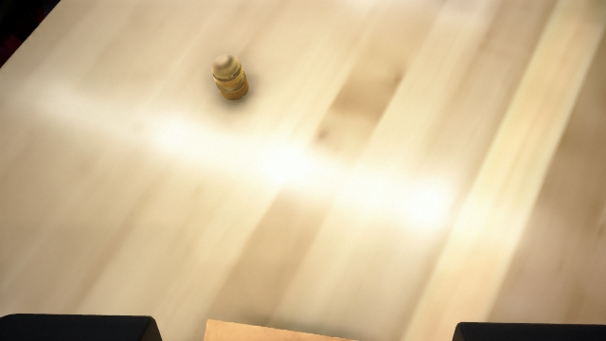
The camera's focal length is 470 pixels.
pixel <68, 34> depth: 27 cm
measured distance pixel <68, 34> to pixel <143, 154>: 10 cm
pixel <122, 149> observed depth: 24 cm
camera-to-pixel <266, 138> distance: 23 cm
depth reading for pixel <20, 114>: 25 cm
pixel <208, 11> depth from viewpoint: 27 cm
